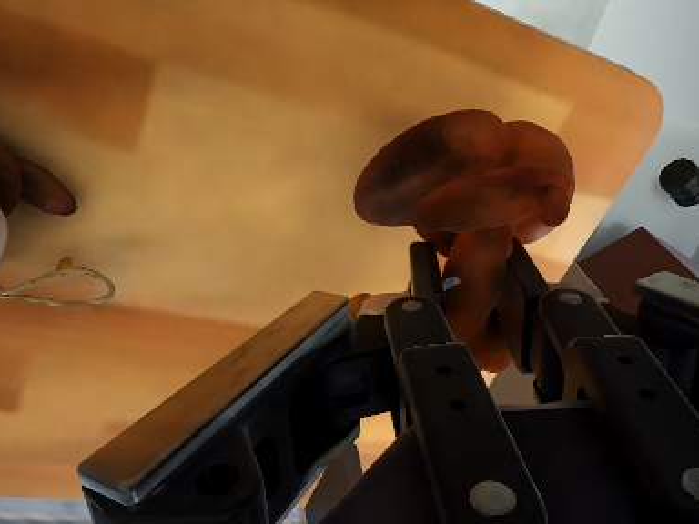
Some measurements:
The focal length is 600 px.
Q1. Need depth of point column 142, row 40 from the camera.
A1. 17.0cm

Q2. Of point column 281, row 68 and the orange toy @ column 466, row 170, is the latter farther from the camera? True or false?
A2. False

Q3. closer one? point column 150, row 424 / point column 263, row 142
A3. Point column 150, row 424

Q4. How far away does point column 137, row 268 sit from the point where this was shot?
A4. 21.2cm

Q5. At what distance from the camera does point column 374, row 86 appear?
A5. 19.0cm

